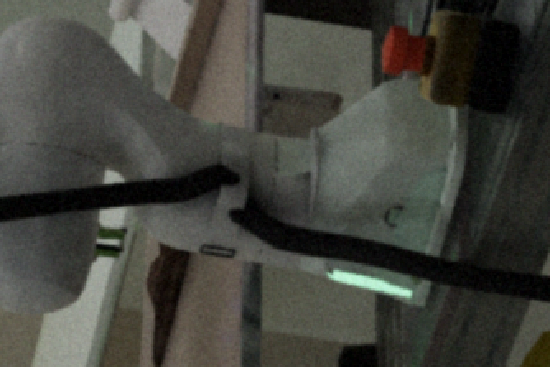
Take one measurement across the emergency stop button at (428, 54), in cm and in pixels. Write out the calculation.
Real size ≈ 10.7 cm
Opposite edges: (382, 46), (513, 69)
Apparent size = √((513 - 382)² + (69 - 46)²) = 133 px
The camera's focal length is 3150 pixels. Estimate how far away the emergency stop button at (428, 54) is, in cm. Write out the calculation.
Depth = focal length × real size / apparent size = 3150 × 10.7 / 133 = 253.4 cm
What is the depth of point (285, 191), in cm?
264.9
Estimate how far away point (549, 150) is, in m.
2.490
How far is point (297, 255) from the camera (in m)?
2.672
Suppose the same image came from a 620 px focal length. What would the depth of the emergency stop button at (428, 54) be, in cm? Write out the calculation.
Depth = focal length × real size / apparent size = 620 × 10.7 / 133 = 49.9 cm
